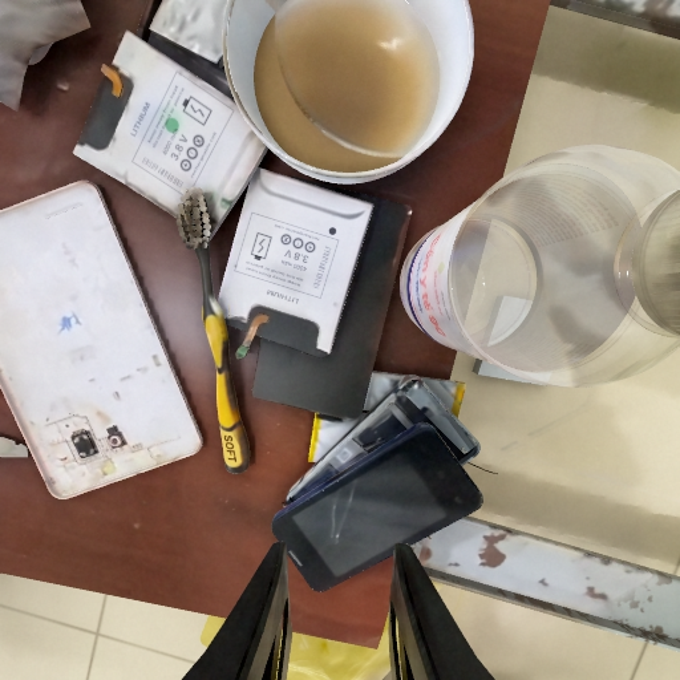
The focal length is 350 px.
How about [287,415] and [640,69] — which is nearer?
[287,415]

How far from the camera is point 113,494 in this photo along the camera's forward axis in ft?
0.761

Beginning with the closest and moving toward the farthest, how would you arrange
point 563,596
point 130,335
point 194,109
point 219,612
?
point 194,109 → point 130,335 → point 219,612 → point 563,596

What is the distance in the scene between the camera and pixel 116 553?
236 millimetres

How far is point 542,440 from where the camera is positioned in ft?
1.188

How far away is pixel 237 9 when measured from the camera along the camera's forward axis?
154mm

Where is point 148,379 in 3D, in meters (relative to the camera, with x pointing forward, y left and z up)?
(0.222, 0.123, -0.025)

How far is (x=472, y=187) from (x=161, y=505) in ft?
0.947

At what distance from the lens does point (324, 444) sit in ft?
0.729

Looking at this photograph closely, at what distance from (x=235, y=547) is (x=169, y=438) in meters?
0.088

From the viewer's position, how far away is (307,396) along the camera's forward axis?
0.217 metres

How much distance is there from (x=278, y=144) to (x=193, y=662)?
0.546 meters

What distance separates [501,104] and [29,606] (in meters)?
0.678

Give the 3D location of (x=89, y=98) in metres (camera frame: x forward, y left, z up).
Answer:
(0.206, 0.149, 0.144)

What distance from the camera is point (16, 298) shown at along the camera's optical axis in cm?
21.6

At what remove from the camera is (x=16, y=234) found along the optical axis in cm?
21.2

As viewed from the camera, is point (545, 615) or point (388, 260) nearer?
point (388, 260)
